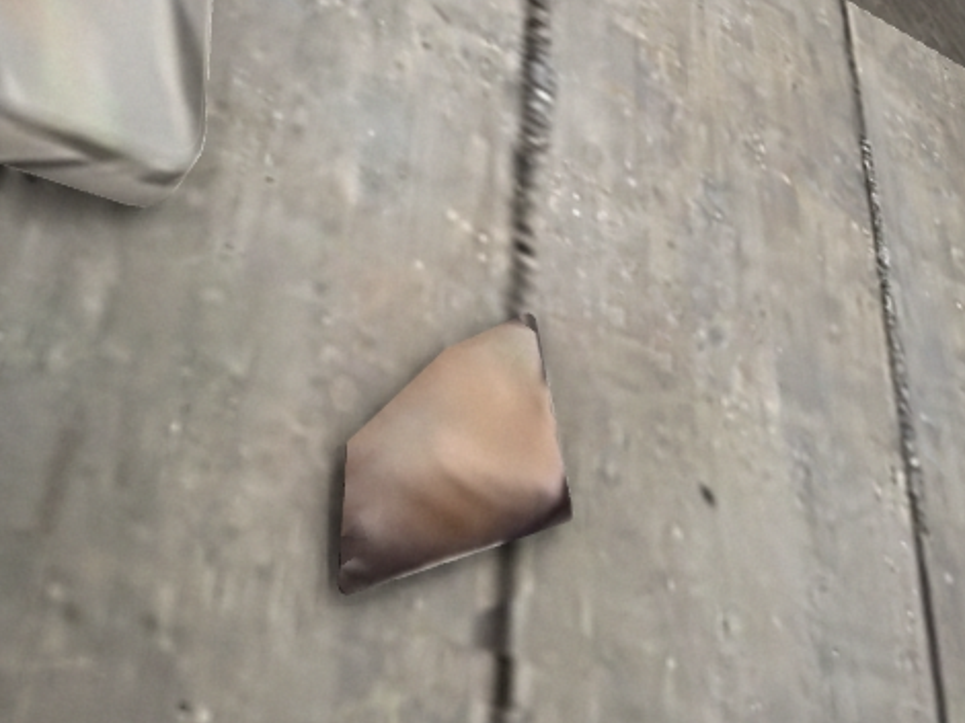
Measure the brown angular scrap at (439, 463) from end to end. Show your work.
Physical size ~ 4.4 cm
Endpoints: (412, 380), (470, 554)
Size in pixels = sqrt((470 - 412)**2 + (554 - 380)**2) = 183 px
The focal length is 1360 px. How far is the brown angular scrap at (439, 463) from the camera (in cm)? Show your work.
Depth = focal length * physical size / size in pixels = 1360 * 4.4 / 183 = 32.7 cm
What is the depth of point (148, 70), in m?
0.30
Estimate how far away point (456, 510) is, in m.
0.31
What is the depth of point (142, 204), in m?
0.31
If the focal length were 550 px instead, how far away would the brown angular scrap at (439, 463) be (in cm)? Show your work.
Depth = focal length * physical size / size in pixels = 550 * 4.4 / 183 = 13.2 cm
